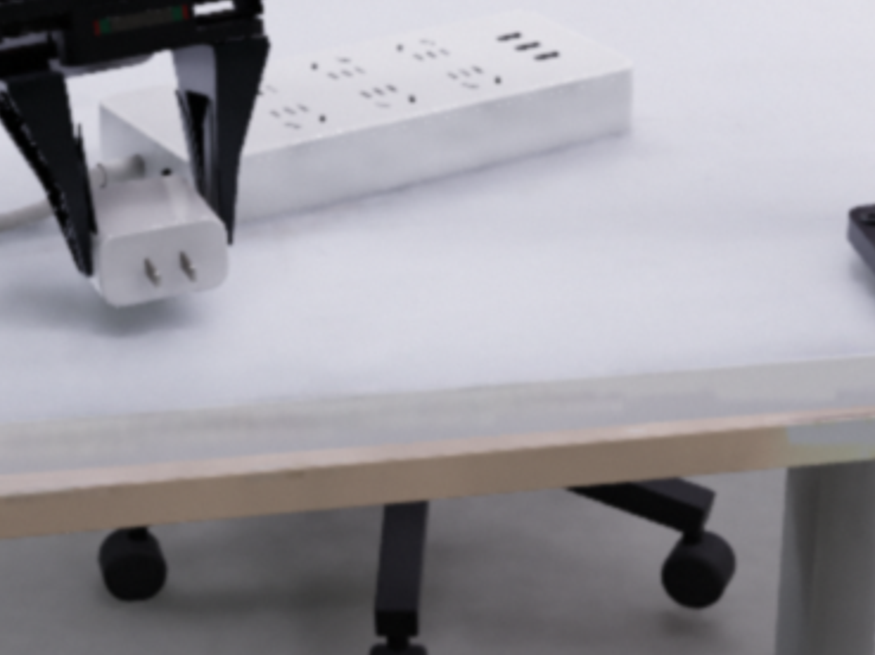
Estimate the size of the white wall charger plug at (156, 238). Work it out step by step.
True span ≈ 4.8 cm
Opposite edges: (92, 250), (225, 226)
Span in pixels = sqrt((225 - 92)^2 + (250 - 226)^2) = 135 px
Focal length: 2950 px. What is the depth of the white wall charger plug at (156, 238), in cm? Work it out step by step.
Depth = focal length * true span / span in pixels = 2950 * 4.8 / 135 = 104.9 cm
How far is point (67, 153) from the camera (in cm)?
102.3
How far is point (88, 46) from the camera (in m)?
1.01
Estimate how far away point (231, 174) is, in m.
1.05
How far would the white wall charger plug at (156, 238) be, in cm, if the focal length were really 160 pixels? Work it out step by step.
Depth = focal length * true span / span in pixels = 160 * 4.8 / 135 = 5.7 cm
